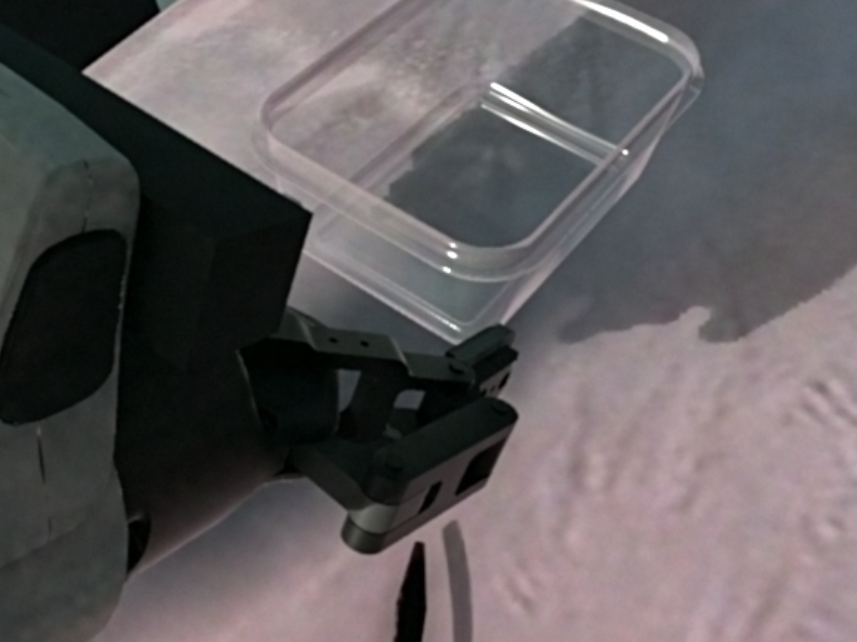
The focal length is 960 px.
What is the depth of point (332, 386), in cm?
24.9
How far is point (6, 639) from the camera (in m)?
0.162
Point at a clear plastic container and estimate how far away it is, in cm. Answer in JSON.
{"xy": [509, 119], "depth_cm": 38.1}
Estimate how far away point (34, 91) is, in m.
0.146
